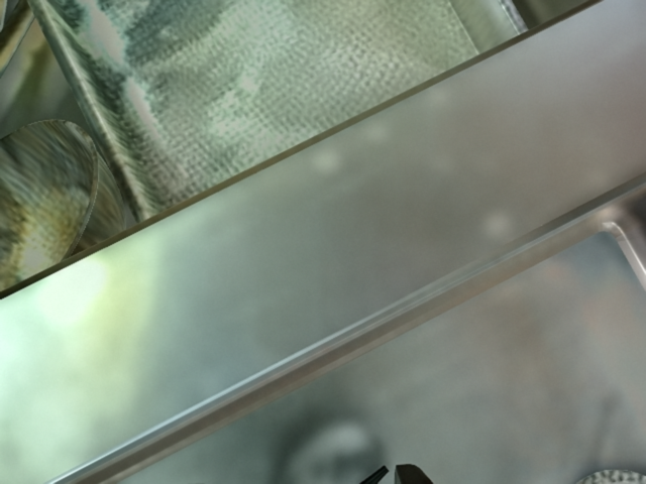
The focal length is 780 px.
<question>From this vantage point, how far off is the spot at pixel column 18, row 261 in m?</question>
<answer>0.416 m</answer>
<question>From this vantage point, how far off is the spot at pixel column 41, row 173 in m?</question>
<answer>0.412 m</answer>
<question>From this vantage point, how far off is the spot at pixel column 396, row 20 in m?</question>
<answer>0.435 m</answer>
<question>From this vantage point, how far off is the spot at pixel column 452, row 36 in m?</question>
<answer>0.437 m</answer>
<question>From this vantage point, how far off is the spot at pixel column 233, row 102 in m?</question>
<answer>0.419 m</answer>
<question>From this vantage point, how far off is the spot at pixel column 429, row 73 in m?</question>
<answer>0.432 m</answer>
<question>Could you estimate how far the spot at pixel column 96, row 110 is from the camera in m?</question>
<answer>0.378 m</answer>
